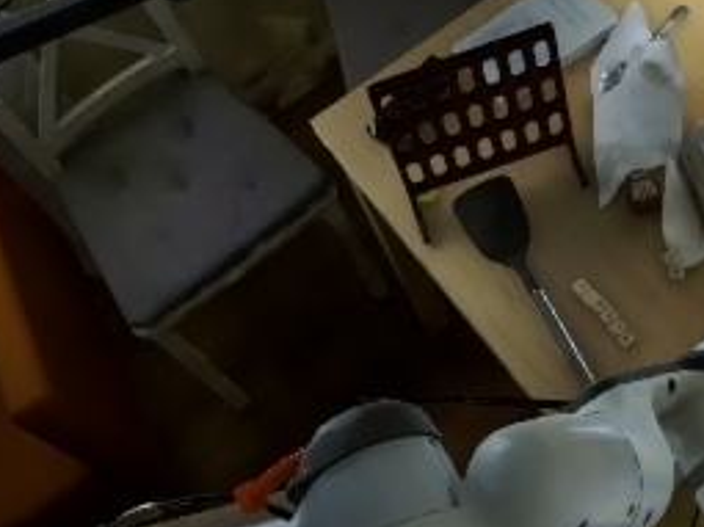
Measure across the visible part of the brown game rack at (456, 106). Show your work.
True size: about 24.9 cm
Edge pixels: (395, 165), (568, 104)
Apparent size = sqrt((568 - 395)^2 + (165 - 104)^2) = 183 px
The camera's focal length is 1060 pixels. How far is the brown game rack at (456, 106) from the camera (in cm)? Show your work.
Depth = focal length * true size / apparent size = 1060 * 24.9 / 183 = 144.2 cm
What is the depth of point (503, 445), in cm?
76.4
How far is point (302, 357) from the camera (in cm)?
232.3
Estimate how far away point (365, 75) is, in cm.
195.4
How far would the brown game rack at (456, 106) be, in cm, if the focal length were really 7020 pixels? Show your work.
Depth = focal length * true size / apparent size = 7020 * 24.9 / 183 = 955.2 cm
